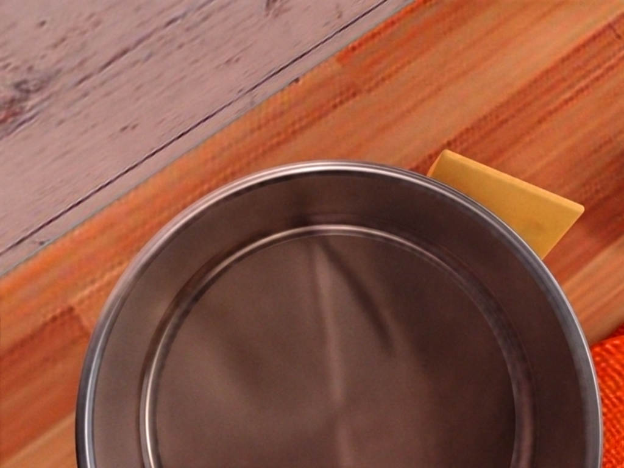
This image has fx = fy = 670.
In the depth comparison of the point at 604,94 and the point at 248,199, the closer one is the point at 248,199.
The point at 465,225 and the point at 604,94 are 12.5 cm apart.
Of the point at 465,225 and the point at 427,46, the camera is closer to the point at 465,225.
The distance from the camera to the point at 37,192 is 18.7 cm.
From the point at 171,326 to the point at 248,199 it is 3.9 cm.
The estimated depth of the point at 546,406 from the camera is 14.3 cm.
